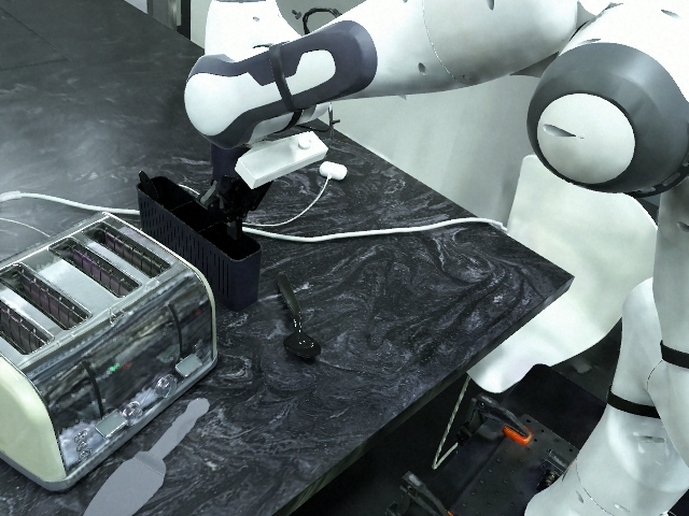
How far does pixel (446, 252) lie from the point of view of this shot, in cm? ~120.7 centimetres
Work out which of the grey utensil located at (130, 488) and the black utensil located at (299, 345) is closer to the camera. The grey utensil
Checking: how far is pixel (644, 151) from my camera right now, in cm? ~40.4 centimetres
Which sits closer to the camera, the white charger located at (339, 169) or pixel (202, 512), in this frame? Pixel (202, 512)
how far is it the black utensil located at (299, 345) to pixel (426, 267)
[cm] ~32.7 centimetres
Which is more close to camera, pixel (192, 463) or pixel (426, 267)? Pixel (192, 463)
